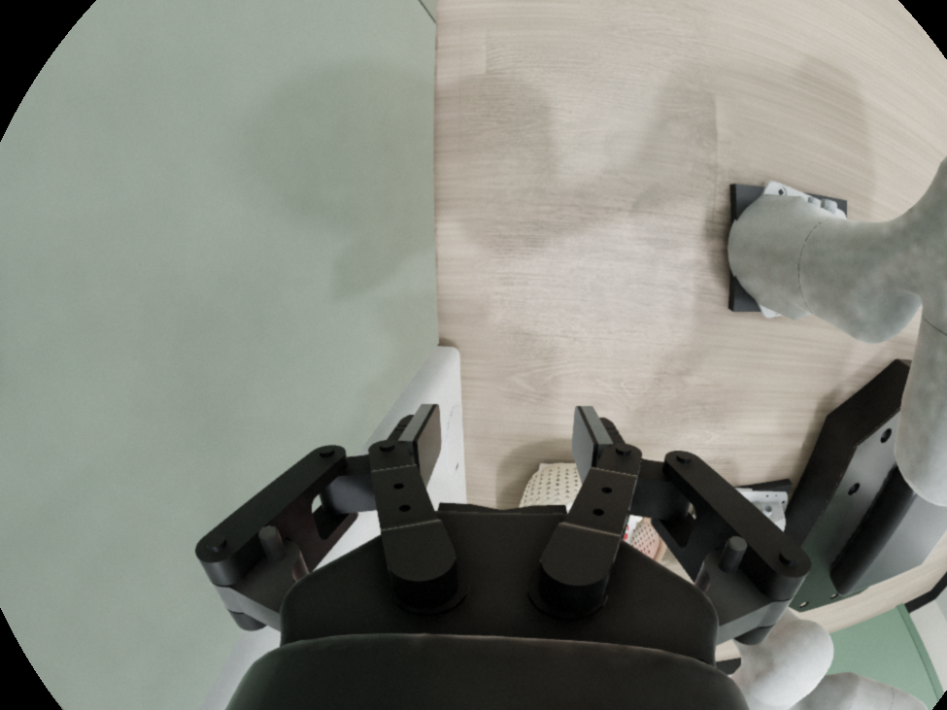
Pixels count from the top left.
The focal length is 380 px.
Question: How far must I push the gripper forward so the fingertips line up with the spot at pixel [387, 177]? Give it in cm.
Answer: 14.7cm.

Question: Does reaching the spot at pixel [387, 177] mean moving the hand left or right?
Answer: Left.

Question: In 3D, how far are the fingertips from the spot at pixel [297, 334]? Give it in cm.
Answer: 11.7cm.

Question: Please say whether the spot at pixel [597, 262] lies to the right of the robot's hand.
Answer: Yes.

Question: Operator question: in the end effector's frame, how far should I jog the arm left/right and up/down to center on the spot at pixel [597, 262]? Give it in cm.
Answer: Right: 11.1cm, up: 7.0cm.

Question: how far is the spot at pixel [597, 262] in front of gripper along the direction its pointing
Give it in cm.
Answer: 34.1cm.

